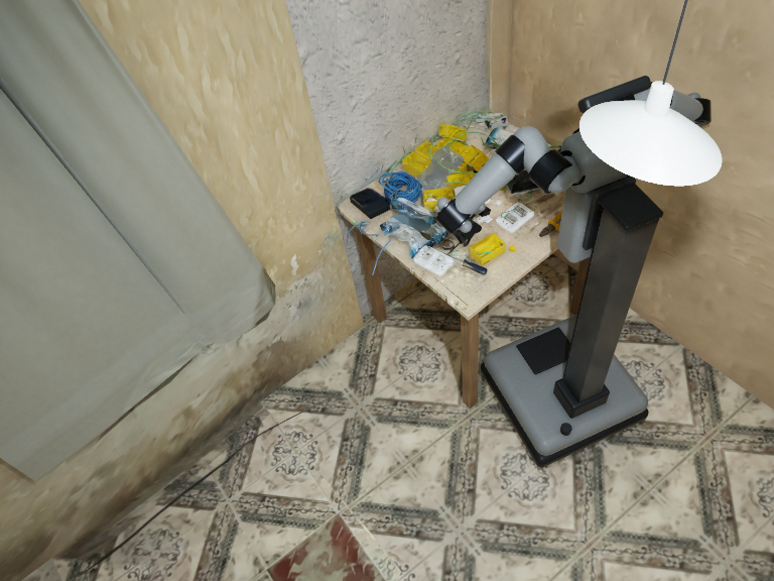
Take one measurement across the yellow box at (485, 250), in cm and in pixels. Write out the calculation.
Physical size ≈ 11.7 cm
Edge pixels: (473, 258), (502, 240)
Size in pixels = √((502 - 473)² + (258 - 240)²) = 34 px
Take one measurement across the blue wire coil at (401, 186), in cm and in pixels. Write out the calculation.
Physical size ≈ 13.3 cm
Edge pixels: (384, 193), (418, 181)
Size in pixels = √((418 - 384)² + (193 - 181)²) = 36 px
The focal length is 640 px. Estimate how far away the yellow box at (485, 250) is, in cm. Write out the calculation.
Distance from the camera = focal length × physical size / size in pixels = 640 × 11.7 / 34 = 220.2 cm
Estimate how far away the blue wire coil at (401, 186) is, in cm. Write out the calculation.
Distance from the camera = focal length × physical size / size in pixels = 640 × 13.3 / 36 = 236.4 cm
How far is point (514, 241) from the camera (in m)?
2.222
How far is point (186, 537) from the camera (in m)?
2.475
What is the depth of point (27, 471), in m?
2.088
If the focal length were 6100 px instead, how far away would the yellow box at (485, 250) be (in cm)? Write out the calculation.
Distance from the camera = focal length × physical size / size in pixels = 6100 × 11.7 / 34 = 2099.1 cm
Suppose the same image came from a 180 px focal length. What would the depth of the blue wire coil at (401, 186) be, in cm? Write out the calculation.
Distance from the camera = focal length × physical size / size in pixels = 180 × 13.3 / 36 = 66.5 cm
